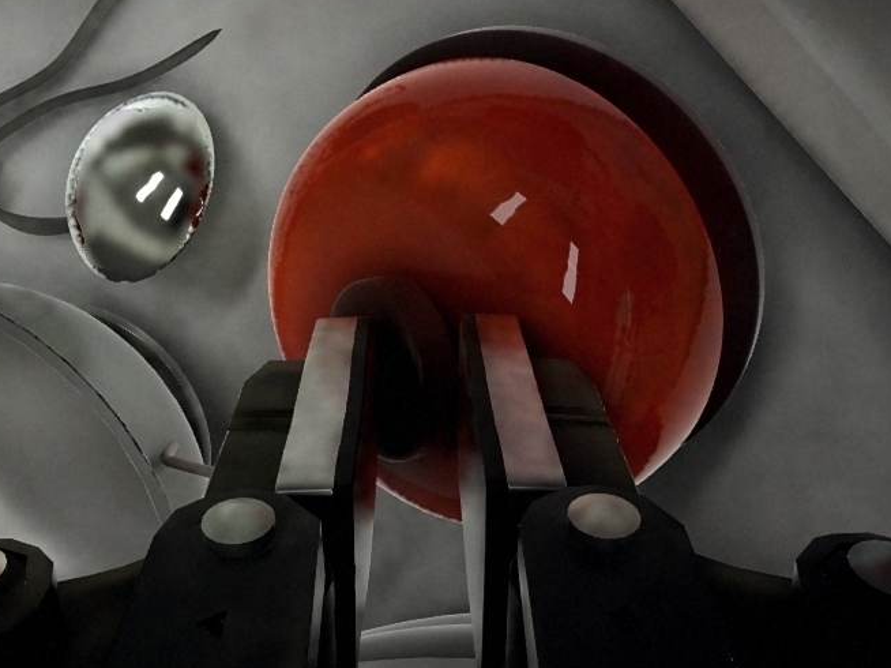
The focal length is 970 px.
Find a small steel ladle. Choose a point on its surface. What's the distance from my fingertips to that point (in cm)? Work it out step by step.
Where the fingertips would meet: pixel (418, 399), depth ~ 11.5 cm
Small steel ladle: pixel (164, 146), depth ~ 17.1 cm
Forward = object depth - fingertip depth = 17.1 - 11.5 = 5.6 cm
Right of the fingertips ~ -4.5 cm
Down from the fingertips ~ -3.6 cm
Straight-line distance = sqrt(forward**2 + right**2 + down**2) = sqrt(5.6**2 + (-4.5)**2 + (-3.6)**2) = 8.0 cm
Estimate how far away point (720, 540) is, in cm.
17.7
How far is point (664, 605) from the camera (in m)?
0.063
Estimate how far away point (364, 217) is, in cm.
12.1
